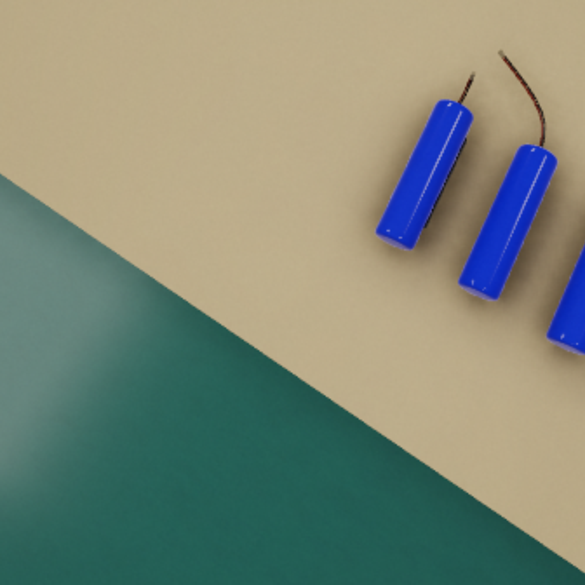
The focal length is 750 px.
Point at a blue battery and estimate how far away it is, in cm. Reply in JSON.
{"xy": [437, 169], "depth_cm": 30.5}
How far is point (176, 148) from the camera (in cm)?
34.7
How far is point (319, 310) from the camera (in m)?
0.318
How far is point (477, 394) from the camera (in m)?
0.301
